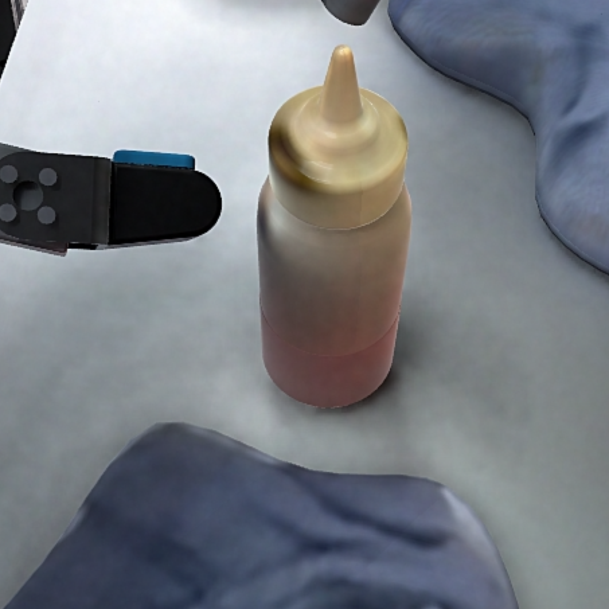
range delta pixel column 258, row 351 minus the sauce squeeze bottle at column 334, row 316 = 63 mm
proximity winner pixel column 32, row 391 vs pixel column 422, row 569 = Pixel column 422, row 569
proximity winner pixel column 410, row 82 vs pixel column 79, row 307 = Pixel column 79, row 307
pixel column 202, row 440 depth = 334 mm
depth at pixel column 102, row 280 = 380 mm
